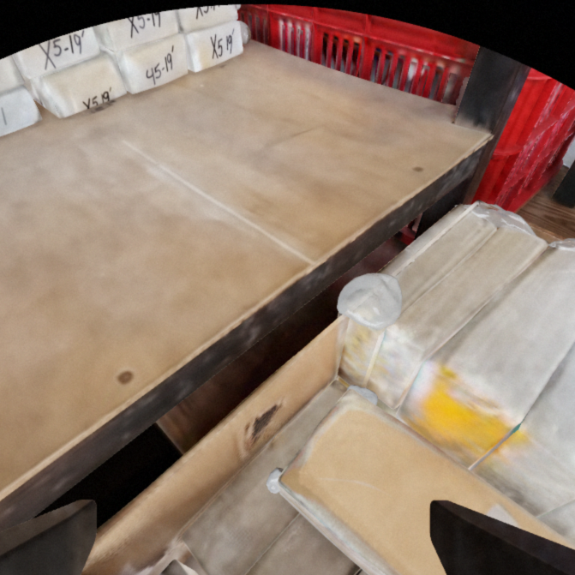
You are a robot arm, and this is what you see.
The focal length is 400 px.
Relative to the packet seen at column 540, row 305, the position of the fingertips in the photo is lower.
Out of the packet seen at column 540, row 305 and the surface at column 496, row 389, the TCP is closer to the surface at column 496, row 389.
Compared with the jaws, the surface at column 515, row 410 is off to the right.
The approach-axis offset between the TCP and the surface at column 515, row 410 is 6 inches.
